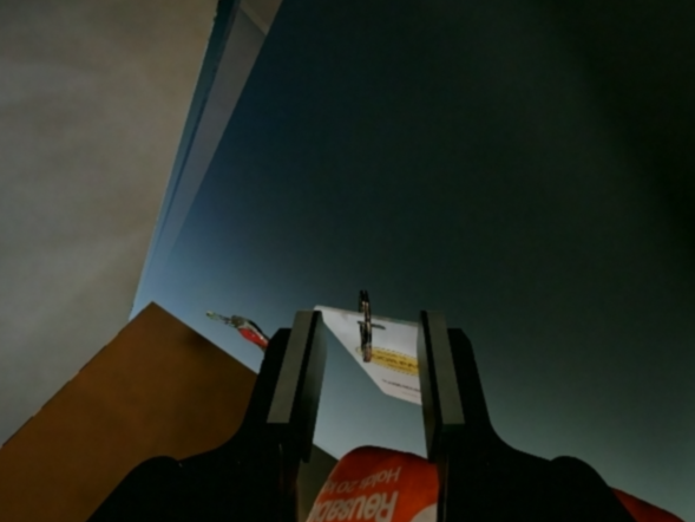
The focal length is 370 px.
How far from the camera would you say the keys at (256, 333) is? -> 217 millimeters.
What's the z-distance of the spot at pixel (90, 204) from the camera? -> 472 millimeters.
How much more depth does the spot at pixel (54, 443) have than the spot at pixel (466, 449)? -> 181 millimeters.
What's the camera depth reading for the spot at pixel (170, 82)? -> 570 millimeters.
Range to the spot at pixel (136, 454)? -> 270 millimeters.
